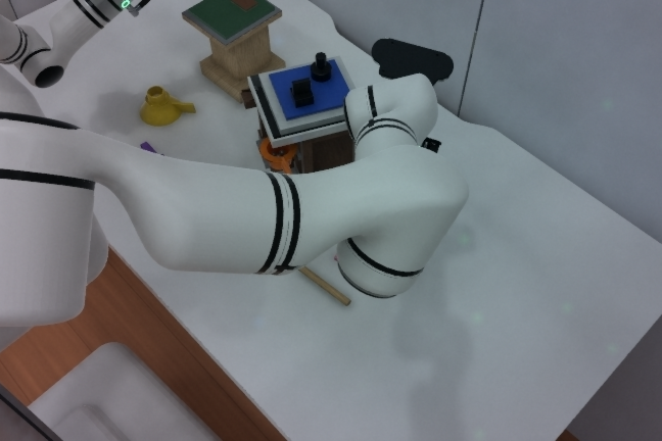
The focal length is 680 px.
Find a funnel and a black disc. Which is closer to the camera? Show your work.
Funnel: pixel (164, 112), depth ≈ 114.5 cm
Black disc: pixel (321, 71), depth ≈ 99.8 cm
Depths: 99.8 < 114.5
Closer: black disc
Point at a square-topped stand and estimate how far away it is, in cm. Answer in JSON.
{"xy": [258, 59], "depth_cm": 117.6}
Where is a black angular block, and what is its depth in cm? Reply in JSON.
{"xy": [297, 96], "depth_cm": 96.9}
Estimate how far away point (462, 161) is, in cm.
111.9
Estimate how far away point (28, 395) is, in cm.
163.8
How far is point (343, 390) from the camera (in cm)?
89.3
